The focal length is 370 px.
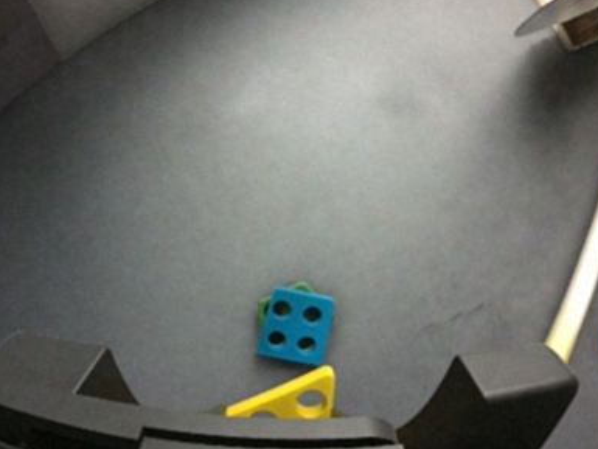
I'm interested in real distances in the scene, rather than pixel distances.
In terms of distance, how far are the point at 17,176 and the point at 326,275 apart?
252mm

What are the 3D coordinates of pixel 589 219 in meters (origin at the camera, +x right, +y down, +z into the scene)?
(0.249, -0.002, 0.254)

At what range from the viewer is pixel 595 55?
0.256m

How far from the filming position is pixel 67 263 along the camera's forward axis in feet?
0.785

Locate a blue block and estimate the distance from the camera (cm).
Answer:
(292,351), 22.7 cm

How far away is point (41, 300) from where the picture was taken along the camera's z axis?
238 mm

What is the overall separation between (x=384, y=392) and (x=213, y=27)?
0.293m

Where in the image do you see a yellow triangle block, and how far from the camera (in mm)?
(274, 400), 139 mm

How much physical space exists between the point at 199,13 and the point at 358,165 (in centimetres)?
16.4

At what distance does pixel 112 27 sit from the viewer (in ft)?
0.789

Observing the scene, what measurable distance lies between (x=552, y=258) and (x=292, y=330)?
0.211 metres

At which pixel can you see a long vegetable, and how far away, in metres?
(594, 255), 0.234 metres

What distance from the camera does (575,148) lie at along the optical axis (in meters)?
0.254

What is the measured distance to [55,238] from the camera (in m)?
0.239

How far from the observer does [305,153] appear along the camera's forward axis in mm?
246

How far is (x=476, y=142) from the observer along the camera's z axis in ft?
0.820

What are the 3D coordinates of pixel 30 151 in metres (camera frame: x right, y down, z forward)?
(-0.211, -0.057, 0.238)
